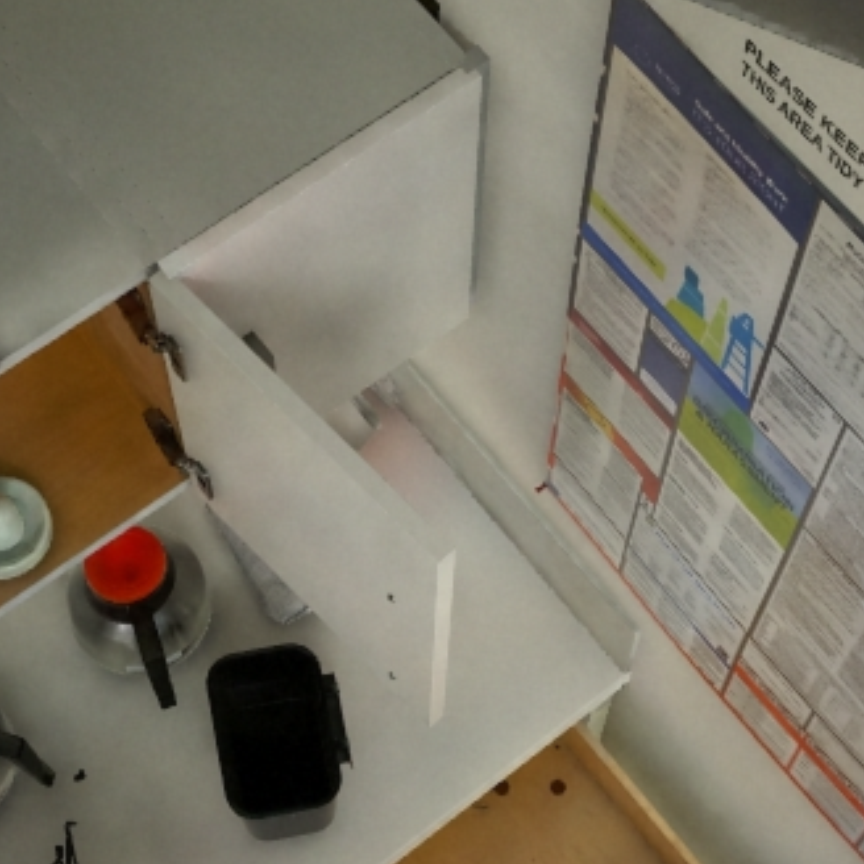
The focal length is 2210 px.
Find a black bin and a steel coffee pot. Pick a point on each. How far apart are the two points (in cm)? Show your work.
Black bin: at (285, 728), depth ≈ 259.5 cm
Steel coffee pot: at (154, 622), depth ≈ 246.6 cm
Gap in the image plane ≈ 18.9 cm
Depth gap = 259.5 − 246.6 = 12.9 cm
Distance = √(gap in the image plane² + depth gap²) = √(18.9² + 12.9²) = 22.9 cm
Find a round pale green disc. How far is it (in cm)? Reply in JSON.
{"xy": [9, 517], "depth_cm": 210.7}
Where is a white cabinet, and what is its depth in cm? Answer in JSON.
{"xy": [335, 301], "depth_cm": 205.1}
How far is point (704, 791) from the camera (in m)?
2.70
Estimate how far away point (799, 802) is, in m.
2.42
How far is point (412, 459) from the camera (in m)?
2.75
